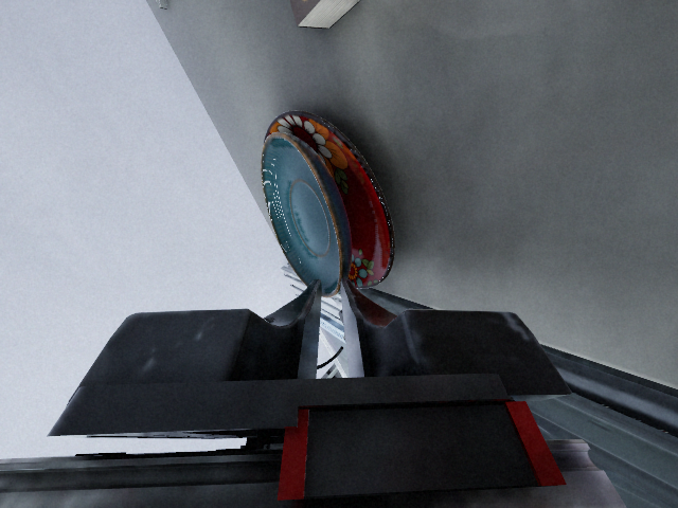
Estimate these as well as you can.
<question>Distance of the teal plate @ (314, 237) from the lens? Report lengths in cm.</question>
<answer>Roughly 19.2 centimetres.</answer>
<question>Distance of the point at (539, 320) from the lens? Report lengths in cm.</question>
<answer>Roughly 11.8 centimetres.</answer>
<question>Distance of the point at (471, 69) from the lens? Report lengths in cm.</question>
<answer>Roughly 8.3 centimetres.</answer>
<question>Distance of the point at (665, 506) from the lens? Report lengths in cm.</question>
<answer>Roughly 12.3 centimetres.</answer>
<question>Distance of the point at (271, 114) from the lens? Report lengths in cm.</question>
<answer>Roughly 18.7 centimetres.</answer>
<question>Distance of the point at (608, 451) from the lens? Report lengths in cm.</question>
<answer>Roughly 13.2 centimetres.</answer>
